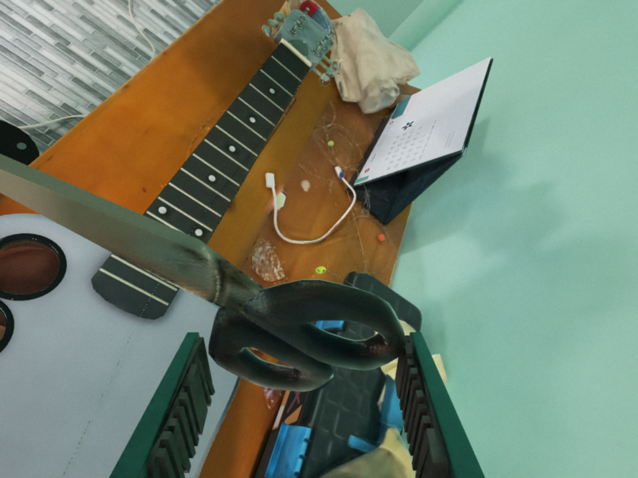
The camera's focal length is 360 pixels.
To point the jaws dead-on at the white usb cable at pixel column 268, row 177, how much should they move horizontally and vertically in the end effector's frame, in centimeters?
To center the white usb cable at pixel column 268, row 177 on the tool axis, the gripper moves 6.4 cm to the left and 6.1 cm down.
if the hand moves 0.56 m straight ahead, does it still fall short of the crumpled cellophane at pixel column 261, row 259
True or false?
false
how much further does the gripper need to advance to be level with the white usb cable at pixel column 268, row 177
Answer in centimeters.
38.2 cm more.
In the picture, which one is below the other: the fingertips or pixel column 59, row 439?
In the picture, pixel column 59, row 439 is below the fingertips.
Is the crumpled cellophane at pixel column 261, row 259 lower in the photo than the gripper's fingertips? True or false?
False.
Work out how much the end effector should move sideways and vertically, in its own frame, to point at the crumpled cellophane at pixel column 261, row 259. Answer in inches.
Move 2.6 in to the left and 5.5 in down.
